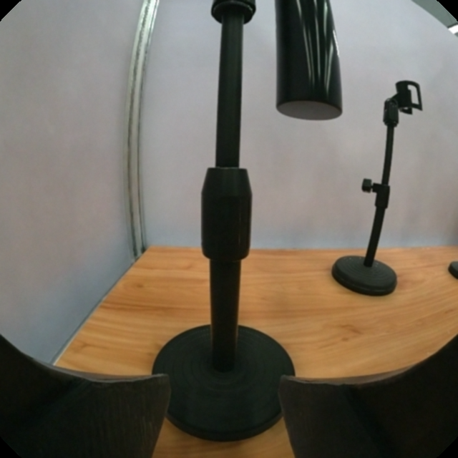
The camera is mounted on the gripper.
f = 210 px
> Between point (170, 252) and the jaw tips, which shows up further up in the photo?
point (170, 252)
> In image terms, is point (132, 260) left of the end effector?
yep
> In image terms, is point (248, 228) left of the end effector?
nope
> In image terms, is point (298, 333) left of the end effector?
nope
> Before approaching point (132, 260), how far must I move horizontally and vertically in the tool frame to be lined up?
left: 209 mm and down: 39 mm
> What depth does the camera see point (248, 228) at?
about 98 mm
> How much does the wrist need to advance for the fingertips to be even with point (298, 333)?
about 105 mm
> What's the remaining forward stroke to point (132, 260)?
about 349 mm
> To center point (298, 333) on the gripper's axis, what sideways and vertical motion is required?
right: 72 mm and down: 49 mm
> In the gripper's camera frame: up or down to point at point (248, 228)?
up
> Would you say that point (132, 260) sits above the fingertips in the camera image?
yep
